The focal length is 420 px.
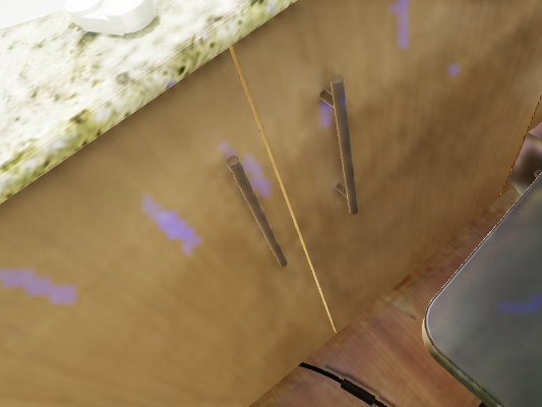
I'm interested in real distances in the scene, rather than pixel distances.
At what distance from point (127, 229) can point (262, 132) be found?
0.13 m

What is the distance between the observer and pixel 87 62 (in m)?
0.24

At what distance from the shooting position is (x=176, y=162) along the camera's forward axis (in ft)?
1.00

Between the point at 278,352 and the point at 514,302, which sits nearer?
the point at 514,302

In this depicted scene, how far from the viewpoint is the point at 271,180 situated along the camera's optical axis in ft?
1.27

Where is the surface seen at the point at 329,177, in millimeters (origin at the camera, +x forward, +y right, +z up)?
(448, 62, 28)

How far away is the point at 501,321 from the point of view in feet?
0.74

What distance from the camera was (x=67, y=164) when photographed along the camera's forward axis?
9.94 inches

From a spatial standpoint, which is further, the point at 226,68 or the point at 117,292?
the point at 117,292

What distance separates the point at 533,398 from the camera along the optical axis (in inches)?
8.09

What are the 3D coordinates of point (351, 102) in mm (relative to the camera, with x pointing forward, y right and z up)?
(387, 73, 93)

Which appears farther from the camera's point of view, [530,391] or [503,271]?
[503,271]

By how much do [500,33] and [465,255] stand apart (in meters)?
0.65

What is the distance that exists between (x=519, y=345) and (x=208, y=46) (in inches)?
9.02

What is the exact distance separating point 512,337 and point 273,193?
0.23m

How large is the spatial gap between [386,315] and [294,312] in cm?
41.3

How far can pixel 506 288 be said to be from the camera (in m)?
0.23

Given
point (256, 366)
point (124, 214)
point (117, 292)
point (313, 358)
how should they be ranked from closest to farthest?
point (124, 214) < point (117, 292) < point (256, 366) < point (313, 358)

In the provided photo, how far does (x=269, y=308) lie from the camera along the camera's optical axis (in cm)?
57.3

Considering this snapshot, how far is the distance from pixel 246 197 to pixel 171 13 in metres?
0.16

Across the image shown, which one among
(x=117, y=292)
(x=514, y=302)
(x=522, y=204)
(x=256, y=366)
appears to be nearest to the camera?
(x=514, y=302)

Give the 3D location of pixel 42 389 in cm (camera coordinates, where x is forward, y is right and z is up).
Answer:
(38.1, -21.4, -17.3)

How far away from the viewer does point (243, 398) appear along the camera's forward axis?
2.480 feet
